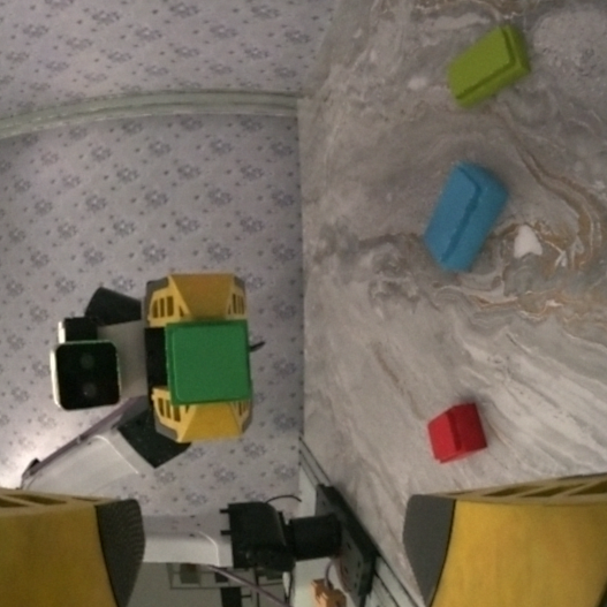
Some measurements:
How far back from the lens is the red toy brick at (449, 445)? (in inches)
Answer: 7.8 in, roughly.
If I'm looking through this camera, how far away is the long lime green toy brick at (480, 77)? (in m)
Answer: It's roughly 0.167 m from the lens.
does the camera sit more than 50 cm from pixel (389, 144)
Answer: No
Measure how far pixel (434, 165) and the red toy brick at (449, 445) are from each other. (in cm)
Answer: It comes to 20.2 cm.
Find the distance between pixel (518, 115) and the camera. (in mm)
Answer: 162 mm from the camera.
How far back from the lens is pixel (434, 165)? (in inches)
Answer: It's about 10.0 in away.
